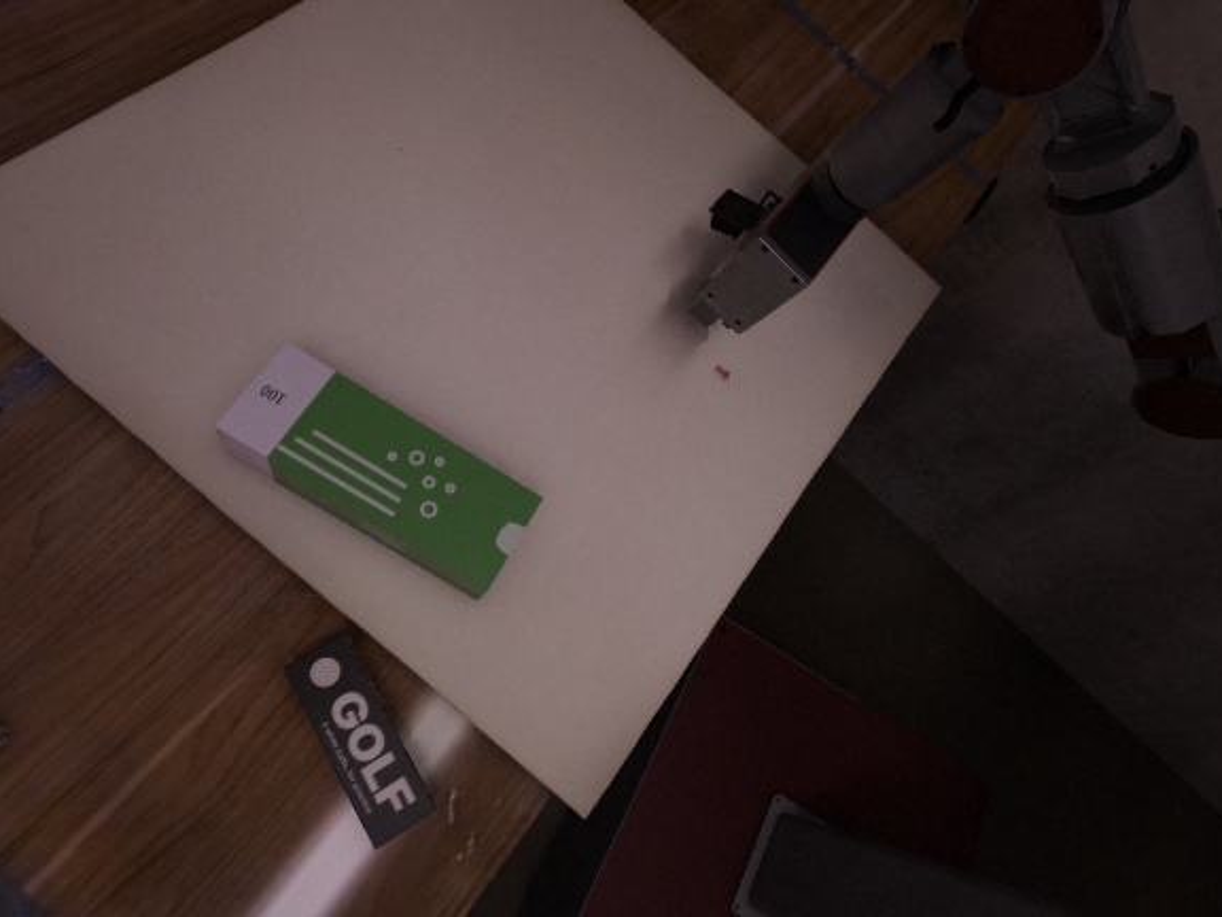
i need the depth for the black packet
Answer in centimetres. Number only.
45.2
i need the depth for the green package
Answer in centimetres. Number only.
47.2
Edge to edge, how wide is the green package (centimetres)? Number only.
8.8
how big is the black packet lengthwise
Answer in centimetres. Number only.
12.6
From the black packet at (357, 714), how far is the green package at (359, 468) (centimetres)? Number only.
15.8
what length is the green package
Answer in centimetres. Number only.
20.2
